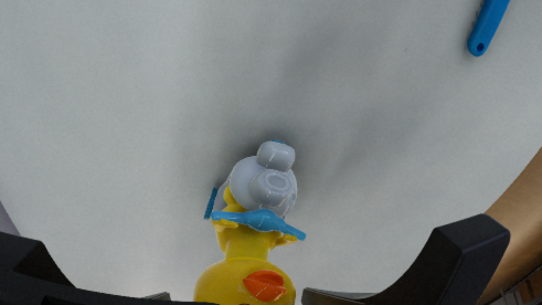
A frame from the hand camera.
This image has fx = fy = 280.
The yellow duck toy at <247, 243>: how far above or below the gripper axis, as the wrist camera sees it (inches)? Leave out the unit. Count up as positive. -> +1.0
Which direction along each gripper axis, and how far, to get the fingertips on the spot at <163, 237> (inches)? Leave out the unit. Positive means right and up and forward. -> (-2.7, -2.0, +4.8)
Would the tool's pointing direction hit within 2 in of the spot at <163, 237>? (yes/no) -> No.
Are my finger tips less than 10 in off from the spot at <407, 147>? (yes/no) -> Yes.
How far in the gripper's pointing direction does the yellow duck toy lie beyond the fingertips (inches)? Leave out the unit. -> 0.8
